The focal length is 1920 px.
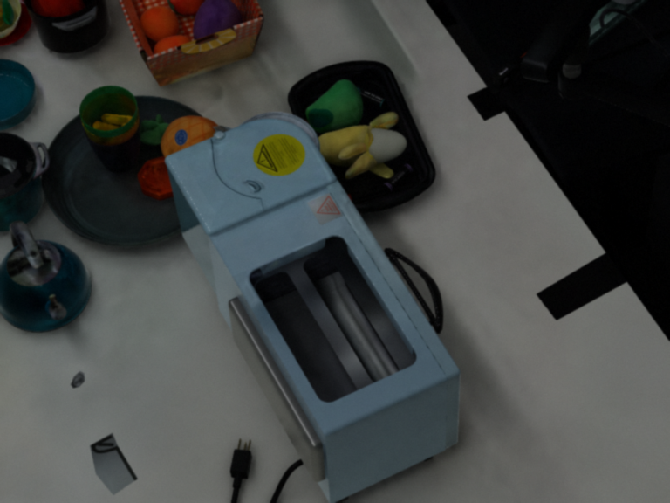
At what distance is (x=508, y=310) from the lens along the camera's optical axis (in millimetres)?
2498

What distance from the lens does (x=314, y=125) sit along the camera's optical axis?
8.650ft

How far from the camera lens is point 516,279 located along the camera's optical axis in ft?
8.280

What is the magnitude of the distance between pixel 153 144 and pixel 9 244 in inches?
9.33

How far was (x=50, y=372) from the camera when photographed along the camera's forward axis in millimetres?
2479

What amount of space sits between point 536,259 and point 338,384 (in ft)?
1.185

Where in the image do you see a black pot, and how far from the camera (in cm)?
[69, 37], 272.5 cm

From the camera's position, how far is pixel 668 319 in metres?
3.329

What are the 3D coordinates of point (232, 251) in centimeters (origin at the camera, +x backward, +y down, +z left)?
(-232.3, 0.1, 12.4)

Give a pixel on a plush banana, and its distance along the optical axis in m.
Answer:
(372,152), 2.586 m

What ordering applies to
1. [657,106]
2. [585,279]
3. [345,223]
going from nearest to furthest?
[657,106] < [345,223] < [585,279]

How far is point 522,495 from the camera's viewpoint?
235.0cm

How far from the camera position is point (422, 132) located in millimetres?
2665

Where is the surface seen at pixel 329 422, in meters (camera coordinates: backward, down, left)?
(-2.186, 0.195, 0.006)

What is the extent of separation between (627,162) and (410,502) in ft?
1.973

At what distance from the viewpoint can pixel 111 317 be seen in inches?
99.26

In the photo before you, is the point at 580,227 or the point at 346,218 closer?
the point at 346,218

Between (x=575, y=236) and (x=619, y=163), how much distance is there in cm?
14.2

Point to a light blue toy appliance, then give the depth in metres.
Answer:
[256, 252], 2.321 metres

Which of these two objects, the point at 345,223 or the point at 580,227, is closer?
the point at 345,223
